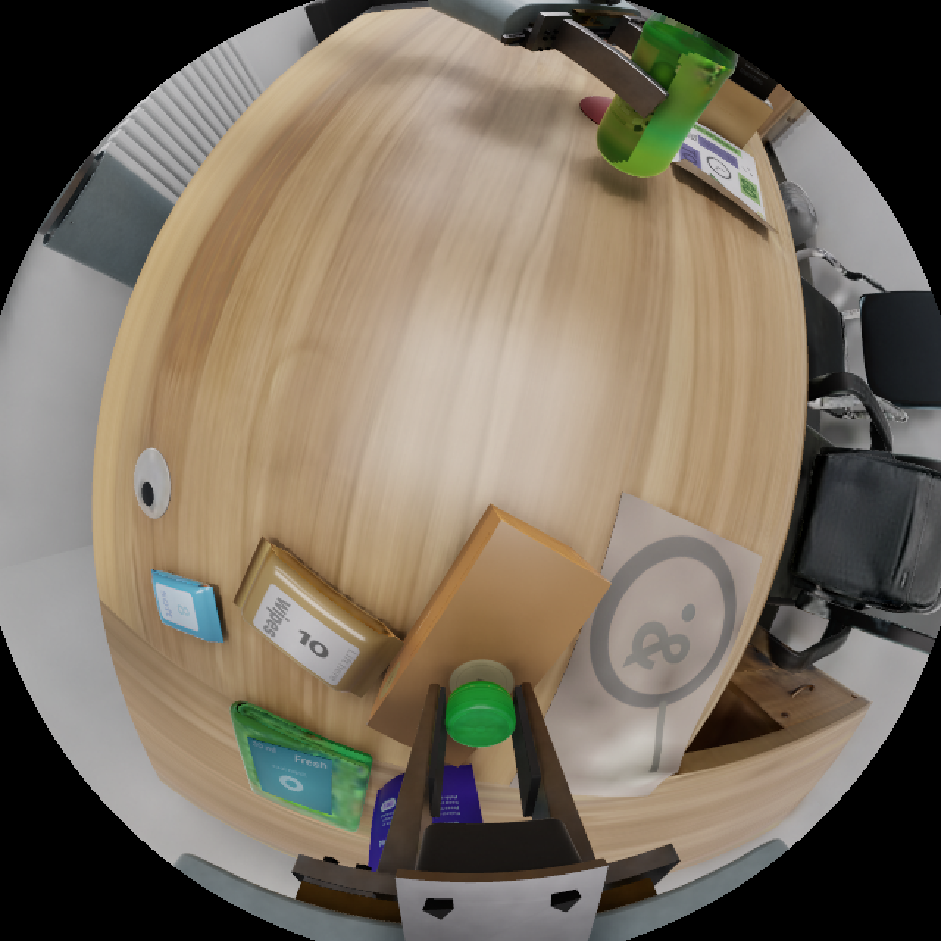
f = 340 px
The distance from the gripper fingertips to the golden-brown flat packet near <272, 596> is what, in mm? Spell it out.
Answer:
one hundred sixty millimetres
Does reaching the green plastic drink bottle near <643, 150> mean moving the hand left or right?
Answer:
right
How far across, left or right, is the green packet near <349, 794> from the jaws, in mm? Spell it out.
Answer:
left by one hundred twenty-one millimetres
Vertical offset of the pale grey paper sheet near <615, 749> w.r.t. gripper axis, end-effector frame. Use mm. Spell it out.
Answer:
down by one hundred sixty-five millimetres
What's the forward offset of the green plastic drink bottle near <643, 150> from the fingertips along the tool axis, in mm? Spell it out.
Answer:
thirty-eight millimetres
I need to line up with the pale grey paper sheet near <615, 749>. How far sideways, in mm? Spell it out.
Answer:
right by one hundred thirty-four millimetres
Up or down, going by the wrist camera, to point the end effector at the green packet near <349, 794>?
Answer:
down
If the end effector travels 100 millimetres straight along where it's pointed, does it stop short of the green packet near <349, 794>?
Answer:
no
